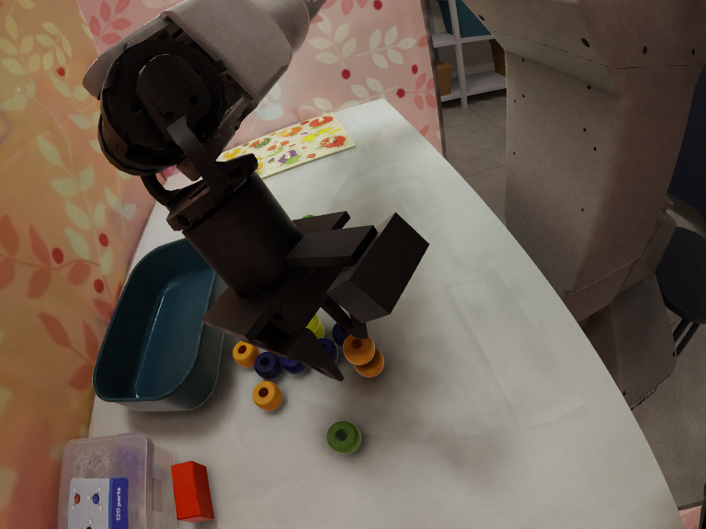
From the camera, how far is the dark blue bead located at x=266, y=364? 13.4 in
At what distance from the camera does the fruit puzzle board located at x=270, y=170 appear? 25.2 in
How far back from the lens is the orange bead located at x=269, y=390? 12.0 in
